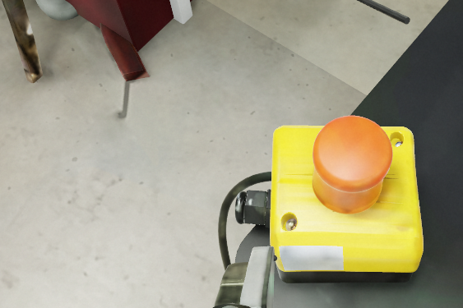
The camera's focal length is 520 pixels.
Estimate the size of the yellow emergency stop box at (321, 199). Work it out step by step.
True size ≈ 10.2 cm
Opposite edges: (236, 200), (418, 198)
Apparent size = √((418 - 236)² + (200 - 198)²) = 182 px
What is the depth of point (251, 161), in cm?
121.2
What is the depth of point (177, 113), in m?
1.256
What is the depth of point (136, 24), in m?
1.251
